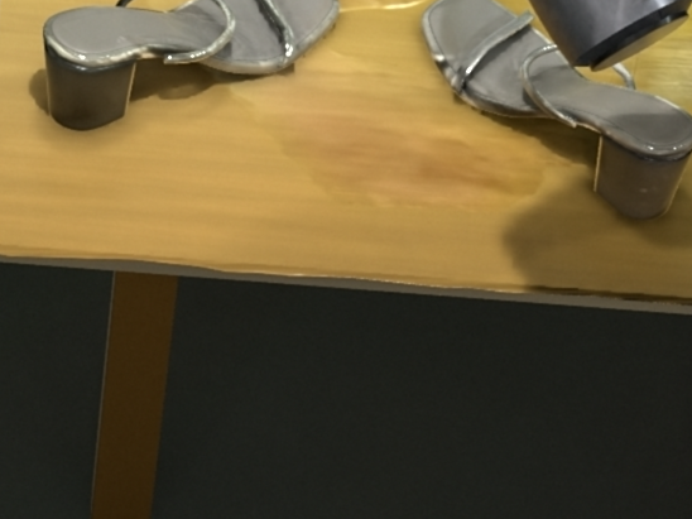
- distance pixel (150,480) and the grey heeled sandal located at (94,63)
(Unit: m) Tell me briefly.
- It comes to 0.40 m.
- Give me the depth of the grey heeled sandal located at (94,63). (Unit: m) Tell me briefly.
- Its depth is about 2.51 m.
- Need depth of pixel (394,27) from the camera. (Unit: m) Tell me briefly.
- It's about 2.68 m away.
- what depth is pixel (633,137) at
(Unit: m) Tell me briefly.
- It's roughly 2.52 m from the lens.
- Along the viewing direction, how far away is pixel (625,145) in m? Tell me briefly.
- Depth: 2.52 m.
